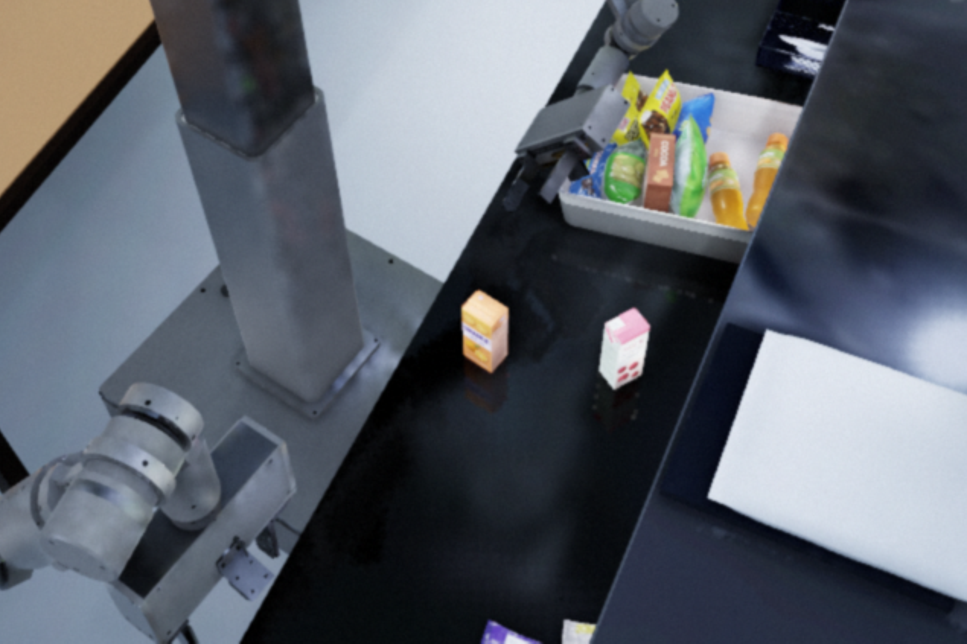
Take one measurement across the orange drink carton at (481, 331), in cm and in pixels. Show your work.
Real span ≈ 5.9 cm
Endpoints: (462, 331), (507, 331)
Span in pixels = 507 − 462 = 45 px
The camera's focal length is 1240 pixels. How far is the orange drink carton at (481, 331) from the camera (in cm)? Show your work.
Distance = focal length × real span / span in pixels = 1240 × 5.9 / 45 = 162.6 cm
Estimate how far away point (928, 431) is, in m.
1.112
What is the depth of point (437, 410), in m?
1.665
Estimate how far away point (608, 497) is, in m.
1.577
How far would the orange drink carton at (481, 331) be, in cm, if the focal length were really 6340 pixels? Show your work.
Distance = focal length × real span / span in pixels = 6340 × 5.9 / 45 = 831.2 cm
